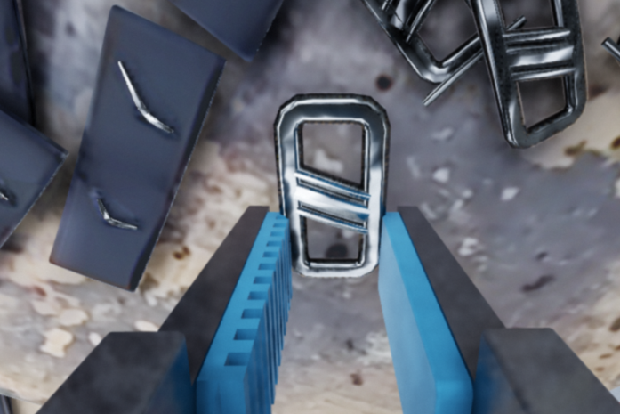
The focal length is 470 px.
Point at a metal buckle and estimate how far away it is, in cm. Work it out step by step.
Position in the image: (362, 202)
Opposite edges: (277, 185), (387, 185)
Size in the image = 387 − 277 = 110 px
Real size ≈ 1.8 cm
Distance = focal length × real size / size in the image = 470 × 1.8 / 110 = 7.7 cm
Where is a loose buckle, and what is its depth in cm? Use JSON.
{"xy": [523, 57], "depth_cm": 8.3}
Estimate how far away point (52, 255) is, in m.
0.106
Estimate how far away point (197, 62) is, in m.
0.082
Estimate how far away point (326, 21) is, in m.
0.087
